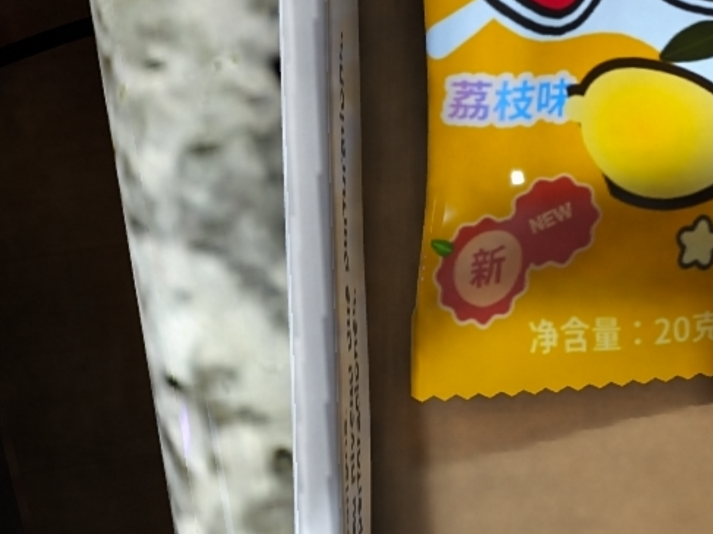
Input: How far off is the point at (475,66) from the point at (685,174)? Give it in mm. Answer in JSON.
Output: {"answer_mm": 30}
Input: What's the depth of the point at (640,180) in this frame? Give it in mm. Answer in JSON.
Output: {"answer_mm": 191}
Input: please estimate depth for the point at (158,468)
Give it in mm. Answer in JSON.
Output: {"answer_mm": 1077}
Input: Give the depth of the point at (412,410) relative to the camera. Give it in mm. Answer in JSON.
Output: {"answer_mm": 214}
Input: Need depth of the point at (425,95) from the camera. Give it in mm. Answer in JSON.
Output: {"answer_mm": 213}
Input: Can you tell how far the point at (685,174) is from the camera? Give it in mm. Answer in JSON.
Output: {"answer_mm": 191}
